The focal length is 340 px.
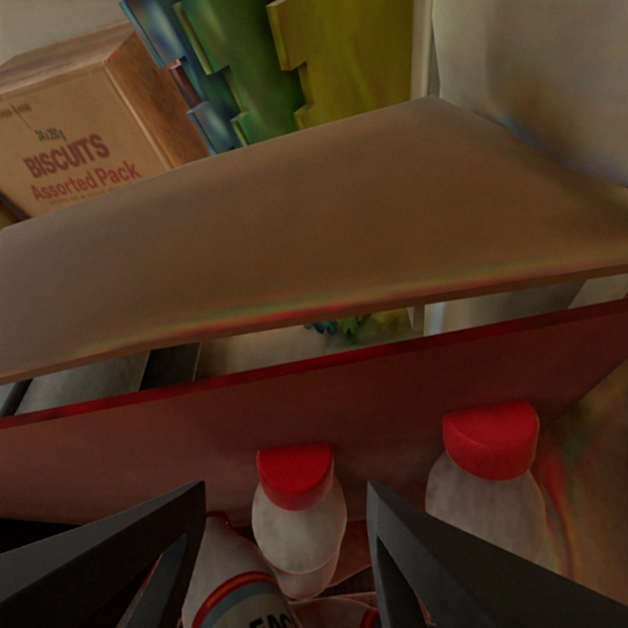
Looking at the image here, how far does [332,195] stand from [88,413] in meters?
0.086

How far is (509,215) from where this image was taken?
0.081m

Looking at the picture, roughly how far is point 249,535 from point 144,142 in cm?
59.2

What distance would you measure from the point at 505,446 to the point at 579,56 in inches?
3.68

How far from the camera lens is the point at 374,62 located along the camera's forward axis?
0.279m

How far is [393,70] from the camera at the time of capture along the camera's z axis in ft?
0.997

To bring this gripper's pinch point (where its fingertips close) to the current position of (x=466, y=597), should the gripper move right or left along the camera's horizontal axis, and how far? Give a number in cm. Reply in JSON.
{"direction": "right", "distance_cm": 2.6}

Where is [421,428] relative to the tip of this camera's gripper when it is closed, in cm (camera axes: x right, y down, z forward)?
(4.2, -1.9, 0.8)

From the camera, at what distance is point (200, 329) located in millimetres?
77

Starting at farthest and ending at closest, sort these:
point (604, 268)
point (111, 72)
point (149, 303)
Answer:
1. point (111, 72)
2. point (149, 303)
3. point (604, 268)

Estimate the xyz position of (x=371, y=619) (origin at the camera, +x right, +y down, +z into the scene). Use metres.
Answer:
(0.028, 0.147, 0.163)

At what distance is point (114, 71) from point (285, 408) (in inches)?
24.03

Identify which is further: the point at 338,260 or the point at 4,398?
the point at 4,398

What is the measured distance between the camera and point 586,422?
0.331 feet

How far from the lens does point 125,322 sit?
0.086 m

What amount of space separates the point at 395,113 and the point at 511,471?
0.131 m

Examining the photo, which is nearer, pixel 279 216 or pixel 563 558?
pixel 279 216

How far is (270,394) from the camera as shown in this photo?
0.077 meters

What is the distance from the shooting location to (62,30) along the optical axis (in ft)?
2.250

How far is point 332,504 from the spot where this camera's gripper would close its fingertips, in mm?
34

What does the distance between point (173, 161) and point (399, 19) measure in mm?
444

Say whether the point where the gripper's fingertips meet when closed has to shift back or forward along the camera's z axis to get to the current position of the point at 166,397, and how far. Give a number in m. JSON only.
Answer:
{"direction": "back", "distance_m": 0.027}

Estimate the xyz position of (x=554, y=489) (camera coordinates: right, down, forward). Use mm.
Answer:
(89, 65, 126)

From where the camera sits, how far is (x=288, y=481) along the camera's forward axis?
0.331 ft

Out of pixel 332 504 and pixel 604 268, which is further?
pixel 332 504

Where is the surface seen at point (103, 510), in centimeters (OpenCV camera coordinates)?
(-9.7, 9.0, 15.6)

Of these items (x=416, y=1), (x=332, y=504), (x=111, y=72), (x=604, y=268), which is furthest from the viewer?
(x=111, y=72)
